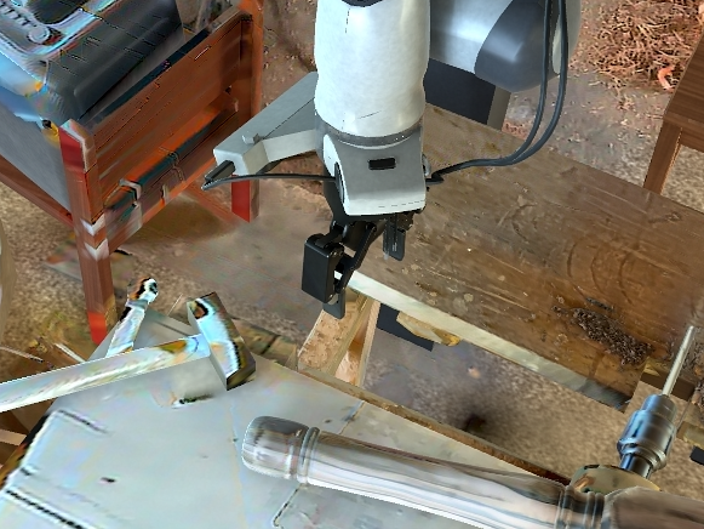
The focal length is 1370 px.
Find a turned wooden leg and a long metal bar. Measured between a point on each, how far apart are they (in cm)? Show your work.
Turned wooden leg: pixel (503, 491), depth ≈ 127.7 cm
Long metal bar: pixel (11, 394), depth ≈ 138.4 cm
Difference in the image plane ≈ 48.9 cm
Depth difference = 138.4 - 127.7 = 10.7 cm
Straight-line distance = √(difference in the image plane² + depth difference²) = √(48.9² + 10.7²) = 50.1 cm
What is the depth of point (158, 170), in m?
2.219
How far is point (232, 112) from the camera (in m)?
2.312
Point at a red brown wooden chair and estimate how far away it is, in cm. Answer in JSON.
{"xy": [181, 119], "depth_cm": 218.2}
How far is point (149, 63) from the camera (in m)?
2.103
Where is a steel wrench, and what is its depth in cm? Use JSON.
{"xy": [141, 293], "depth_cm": 147.9}
